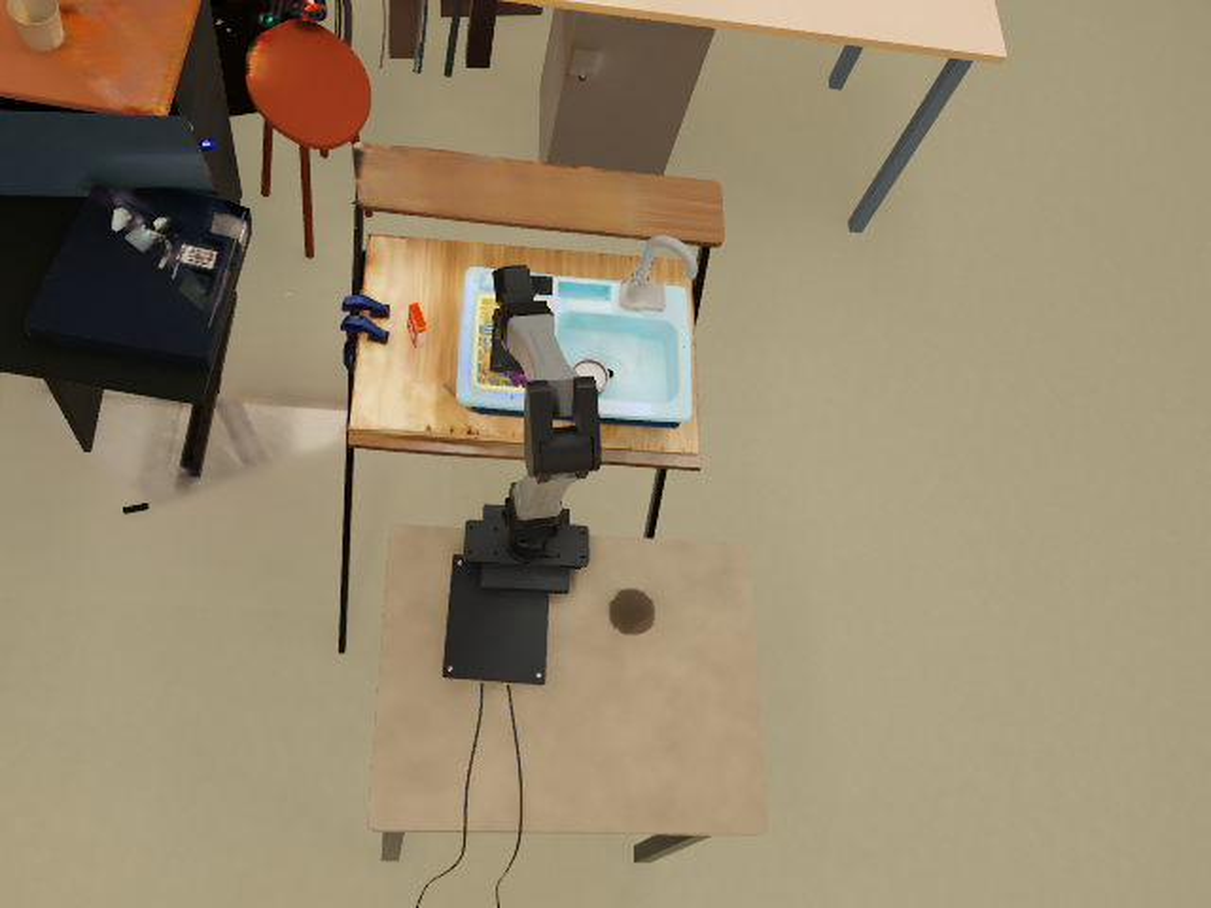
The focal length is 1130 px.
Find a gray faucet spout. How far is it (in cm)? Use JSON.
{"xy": [638, 282], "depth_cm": 191.0}
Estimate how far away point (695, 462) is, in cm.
195.2
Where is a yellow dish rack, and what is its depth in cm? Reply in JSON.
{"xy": [487, 309], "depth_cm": 189.2}
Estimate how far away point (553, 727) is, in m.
1.73
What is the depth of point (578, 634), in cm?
180.0
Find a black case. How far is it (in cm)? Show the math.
Pixel: (144, 192)
Opposite edges: (119, 355), (127, 115)
Size in pixels = √((127 − 119)² + (355 − 115)²) = 240 px
Actual size ≈ 39.5 cm
Distance from the camera = focal length × actual size / size in pixels = 1130 × 39.5 / 240 = 186.0 cm
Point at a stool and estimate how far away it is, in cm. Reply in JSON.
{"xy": [309, 72], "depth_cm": 250.9}
